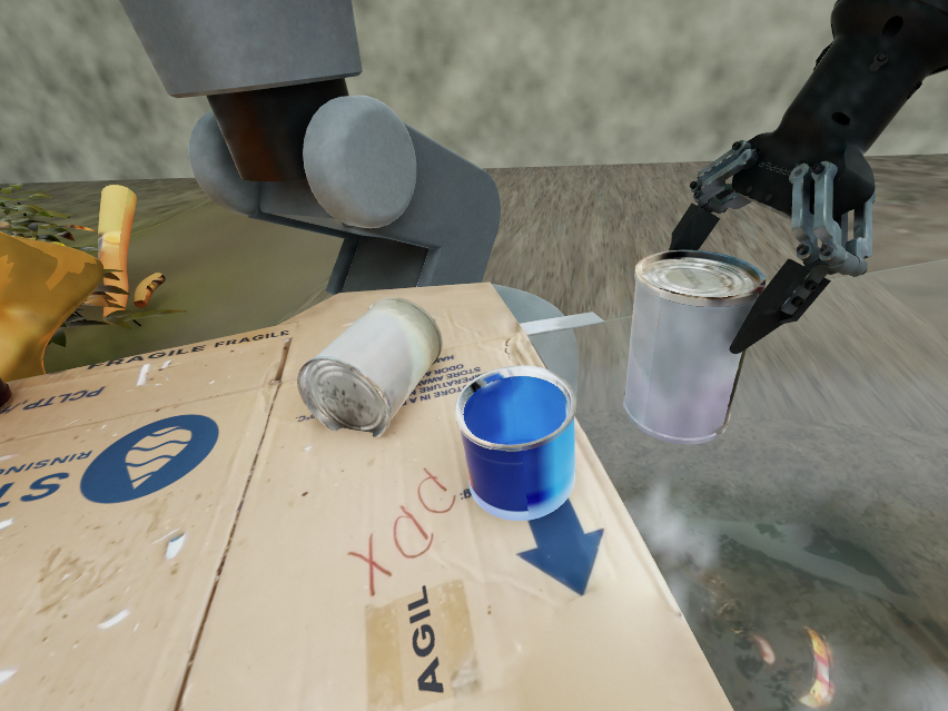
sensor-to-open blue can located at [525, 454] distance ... 236 millimeters.
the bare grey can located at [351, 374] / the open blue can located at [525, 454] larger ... The bare grey can.
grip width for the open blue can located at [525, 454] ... 63 millimeters.
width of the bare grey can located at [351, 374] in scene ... 71 millimeters.
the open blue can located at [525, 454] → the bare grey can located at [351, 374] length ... 147 millimeters.
